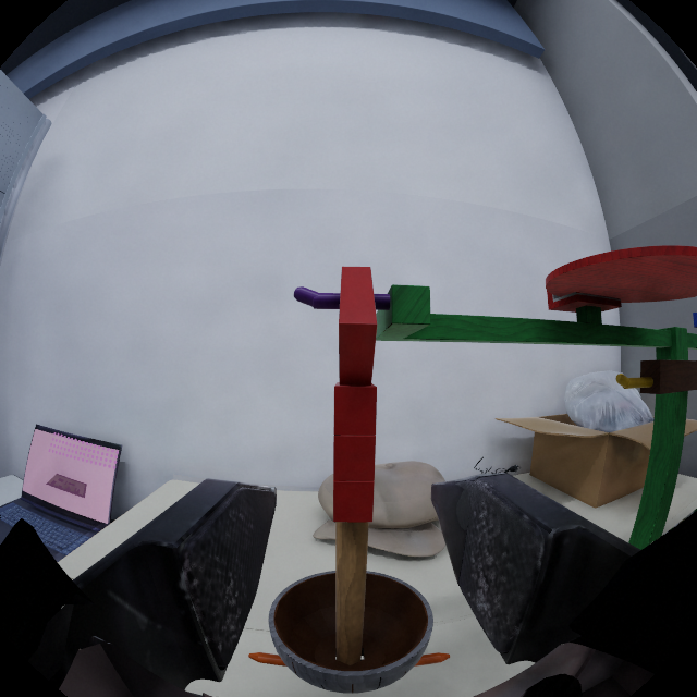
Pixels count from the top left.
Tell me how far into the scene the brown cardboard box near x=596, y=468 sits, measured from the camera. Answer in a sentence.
The z-distance from the camera to the brown cardboard box near x=596, y=468 is 42.0 cm.
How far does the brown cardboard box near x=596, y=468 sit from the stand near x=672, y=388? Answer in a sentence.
A straight line from the stand near x=672, y=388 to the brown cardboard box near x=596, y=468 would be 45.8 cm long.
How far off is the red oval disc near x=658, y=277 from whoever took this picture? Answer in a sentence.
The z-distance from the camera to the red oval disc near x=658, y=277 is 9.6 cm.
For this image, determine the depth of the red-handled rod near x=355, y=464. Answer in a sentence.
The scene depth at the red-handled rod near x=355, y=464 is 9.9 cm.
